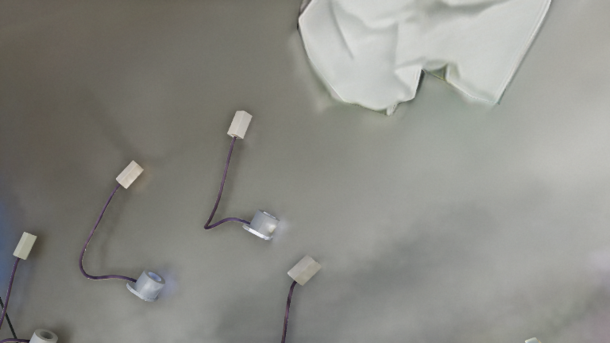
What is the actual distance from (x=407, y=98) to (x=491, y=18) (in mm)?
101

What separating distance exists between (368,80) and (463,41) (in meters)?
0.091

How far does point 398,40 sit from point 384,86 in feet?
0.136

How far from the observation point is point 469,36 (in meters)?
0.529

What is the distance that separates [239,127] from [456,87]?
0.654ft

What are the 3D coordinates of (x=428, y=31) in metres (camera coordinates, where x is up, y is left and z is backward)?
(0.123, -0.108, -0.518)

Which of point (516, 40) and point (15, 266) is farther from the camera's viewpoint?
point (15, 266)

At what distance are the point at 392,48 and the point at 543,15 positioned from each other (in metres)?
0.137

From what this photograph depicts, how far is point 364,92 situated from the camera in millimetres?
543

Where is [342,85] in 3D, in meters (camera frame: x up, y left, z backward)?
(0.080, -0.035, -0.548)

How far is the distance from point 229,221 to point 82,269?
149mm

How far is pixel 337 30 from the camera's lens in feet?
1.798

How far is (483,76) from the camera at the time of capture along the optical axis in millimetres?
529

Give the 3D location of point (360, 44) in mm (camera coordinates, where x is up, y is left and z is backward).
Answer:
(116, -51, -541)

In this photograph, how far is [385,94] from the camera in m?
0.538

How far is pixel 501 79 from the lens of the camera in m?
0.526

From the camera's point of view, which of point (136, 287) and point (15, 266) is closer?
point (136, 287)

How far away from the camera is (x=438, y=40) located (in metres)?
0.523

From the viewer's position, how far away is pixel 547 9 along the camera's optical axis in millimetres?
525

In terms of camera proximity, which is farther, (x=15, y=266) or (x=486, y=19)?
(x=15, y=266)

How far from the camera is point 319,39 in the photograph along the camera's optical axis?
0.555 m
